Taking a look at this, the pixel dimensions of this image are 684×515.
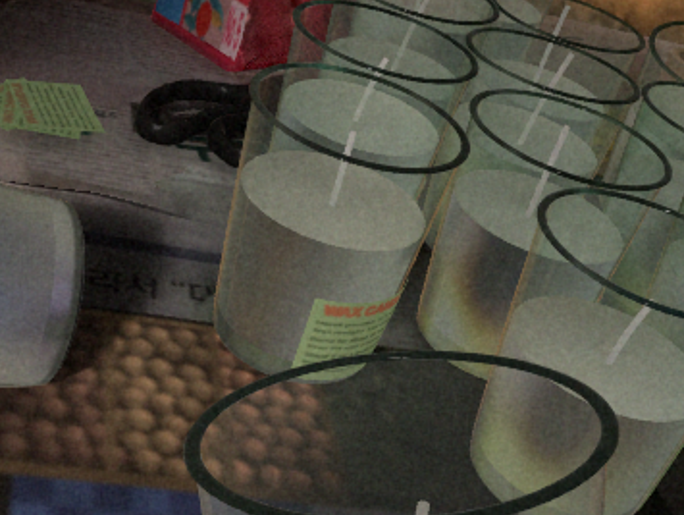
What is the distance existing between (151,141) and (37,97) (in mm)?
50

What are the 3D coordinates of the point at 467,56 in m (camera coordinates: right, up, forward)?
(0.046, 0.074, 0.448)

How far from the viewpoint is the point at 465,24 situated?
47.8 cm

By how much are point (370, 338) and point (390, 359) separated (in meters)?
0.157

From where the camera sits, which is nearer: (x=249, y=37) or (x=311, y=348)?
(x=311, y=348)

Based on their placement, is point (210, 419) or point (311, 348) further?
point (311, 348)

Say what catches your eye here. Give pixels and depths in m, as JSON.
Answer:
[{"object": "glass candle", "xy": [297, 257], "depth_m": 0.361}]

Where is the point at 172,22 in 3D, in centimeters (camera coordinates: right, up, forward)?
(-8.6, 11.9, 61.2)

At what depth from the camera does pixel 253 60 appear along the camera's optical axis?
1.963 ft

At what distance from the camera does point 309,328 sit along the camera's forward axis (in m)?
0.373

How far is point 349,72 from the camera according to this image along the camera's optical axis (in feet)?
1.303

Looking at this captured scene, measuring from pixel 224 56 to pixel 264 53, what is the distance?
0.022 metres

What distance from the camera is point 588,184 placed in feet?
1.229

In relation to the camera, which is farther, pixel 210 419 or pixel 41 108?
pixel 41 108

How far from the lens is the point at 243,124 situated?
531 millimetres

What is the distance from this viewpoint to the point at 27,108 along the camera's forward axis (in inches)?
18.98

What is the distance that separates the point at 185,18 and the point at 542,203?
1.007ft

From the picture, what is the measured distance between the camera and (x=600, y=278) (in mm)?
320
